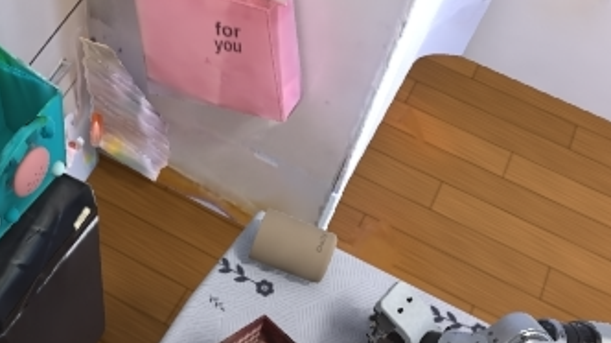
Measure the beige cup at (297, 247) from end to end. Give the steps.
True size ~ 10.6 cm
Edges: (257, 232), (330, 261)
Size in the image = sqrt((330 - 257)**2 + (261 - 232)**2) = 79 px
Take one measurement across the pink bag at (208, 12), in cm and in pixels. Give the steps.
True size ~ 31.4 cm
Edges: (138, 19), (294, 5)
Size in the image = sqrt((294 - 138)**2 + (19 - 5)**2) = 157 px
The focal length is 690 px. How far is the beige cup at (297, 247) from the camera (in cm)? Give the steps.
Distance = focal length * true size / size in the image = 690 * 10.6 / 79 = 92.6 cm
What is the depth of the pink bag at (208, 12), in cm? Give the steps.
Distance = focal length * true size / size in the image = 690 * 31.4 / 157 = 138.0 cm
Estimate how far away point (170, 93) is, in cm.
150.7
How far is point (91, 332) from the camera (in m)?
1.591
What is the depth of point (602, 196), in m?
2.135
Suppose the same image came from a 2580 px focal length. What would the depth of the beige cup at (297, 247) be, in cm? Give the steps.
Distance = focal length * true size / size in the image = 2580 * 10.6 / 79 = 346.2 cm
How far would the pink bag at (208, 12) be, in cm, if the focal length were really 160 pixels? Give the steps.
Distance = focal length * true size / size in the image = 160 * 31.4 / 157 = 32.0 cm
